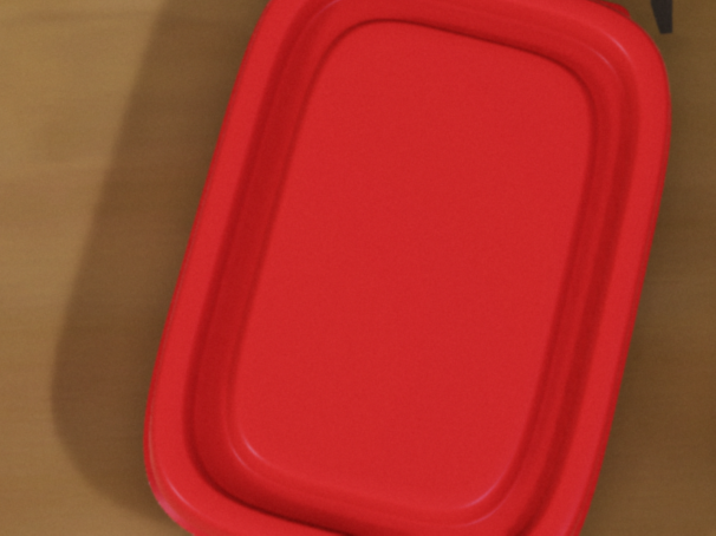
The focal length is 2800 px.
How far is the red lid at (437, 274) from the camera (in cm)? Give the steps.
Actual size ≈ 8.8 cm
Endpoints: (195, 219), (635, 319)
Size in pixels = √((635 - 195)² + (319 - 219)²) = 451 px
Depth = focal length · actual size / size in pixels = 2800 · 8.8 / 451 = 54.6 cm
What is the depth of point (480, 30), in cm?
57.0
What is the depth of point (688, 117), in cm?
59.8
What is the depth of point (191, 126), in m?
0.594
